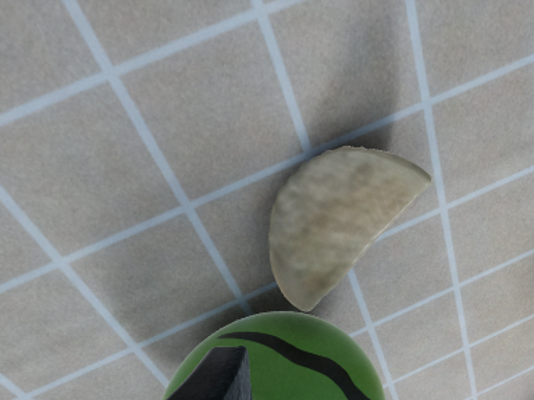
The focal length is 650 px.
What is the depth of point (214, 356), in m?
0.10
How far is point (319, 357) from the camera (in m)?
0.20
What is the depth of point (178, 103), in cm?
16.8
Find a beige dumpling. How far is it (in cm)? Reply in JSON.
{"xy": [319, 217], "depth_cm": 19.2}
